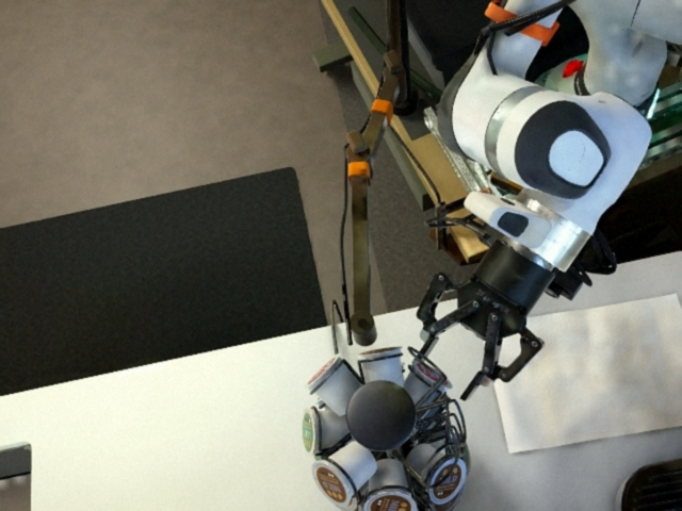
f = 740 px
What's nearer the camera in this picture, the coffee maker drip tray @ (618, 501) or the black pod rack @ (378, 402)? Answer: The black pod rack.
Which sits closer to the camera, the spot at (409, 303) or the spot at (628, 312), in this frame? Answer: The spot at (628, 312).
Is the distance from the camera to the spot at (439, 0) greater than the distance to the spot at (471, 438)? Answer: Yes.
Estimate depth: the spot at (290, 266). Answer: 83.5in.
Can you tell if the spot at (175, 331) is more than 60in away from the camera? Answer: Yes.
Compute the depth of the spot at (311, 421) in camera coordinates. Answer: 28.8in.
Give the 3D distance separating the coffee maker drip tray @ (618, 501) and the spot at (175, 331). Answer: 55.8in.
